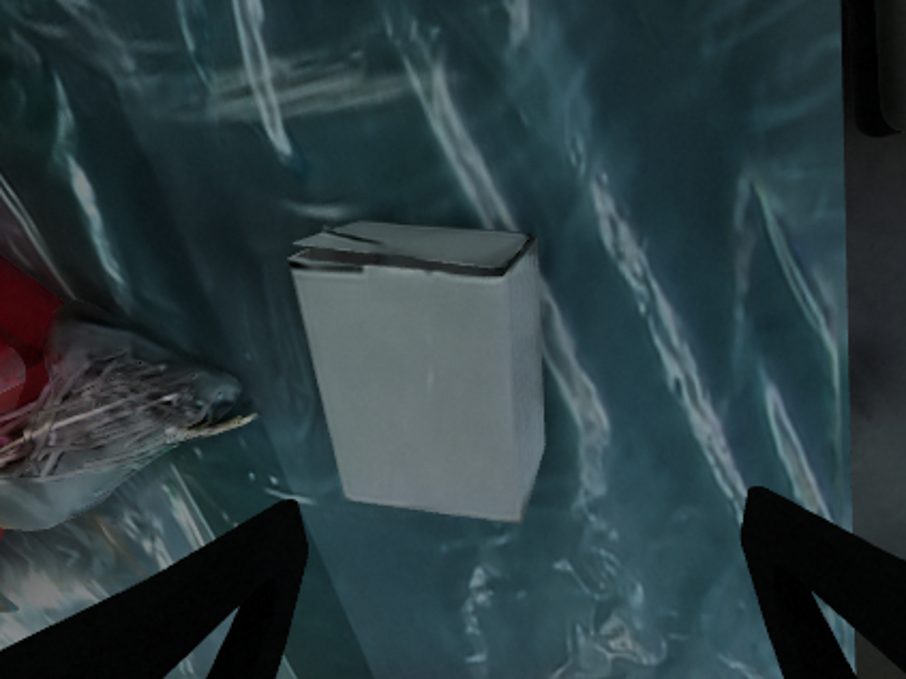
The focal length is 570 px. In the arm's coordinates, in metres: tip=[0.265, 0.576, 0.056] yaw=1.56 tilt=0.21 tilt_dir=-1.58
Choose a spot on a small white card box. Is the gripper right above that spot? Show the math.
Small white card box: at (463, 339)
Where the gripper would land: (591, 279)
Offset right in the image ≈ -0.042 m
Offset up in the image ≈ -0.004 m
Image right, in the arm's axes = (cos(yaw), sin(yaw)) = (cos(1.56), sin(1.56)) = (0.011, 1.000)
Image up, in the arm's axes = (-sin(yaw), cos(yaw)) = (-1.000, 0.011)
Move = offset right · image right + offset up · image up = -0.042 · (0.011, 1.000) + (-0.004) · (-1.000, 0.011) = (0.004, -0.042) m
New position = tip + move = (0.265, 0.576) + (0.004, -0.042) = (0.269, 0.534) m
Distance to move = √(0.004² + (-0.042)²) = 0.042 m
Lined up (within 0.02 m)? 0.042 ≥ 0.02, so no
